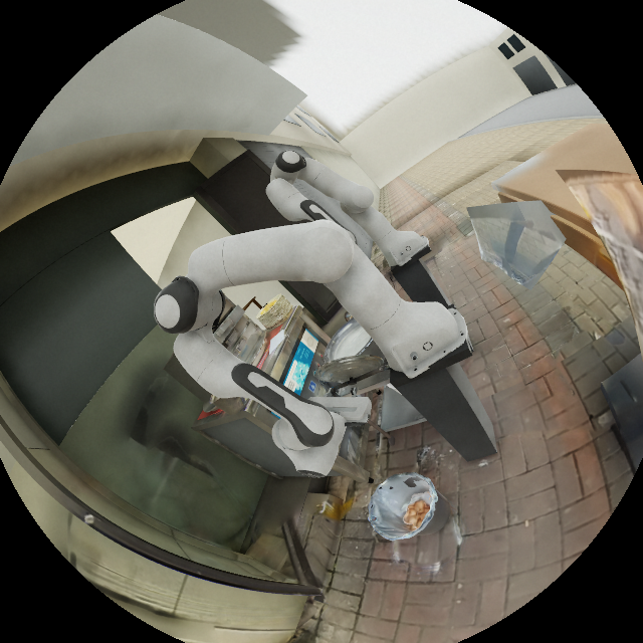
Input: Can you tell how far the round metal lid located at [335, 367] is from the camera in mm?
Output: 814 mm
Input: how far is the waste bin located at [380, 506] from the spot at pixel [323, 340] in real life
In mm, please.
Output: 860 mm
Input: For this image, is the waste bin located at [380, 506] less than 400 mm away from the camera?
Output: no
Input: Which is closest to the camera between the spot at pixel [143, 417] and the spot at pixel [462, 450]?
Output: the spot at pixel [462, 450]
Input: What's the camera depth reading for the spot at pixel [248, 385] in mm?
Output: 463 mm
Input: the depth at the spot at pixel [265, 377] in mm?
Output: 492 mm
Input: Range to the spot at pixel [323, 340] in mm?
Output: 1276 mm
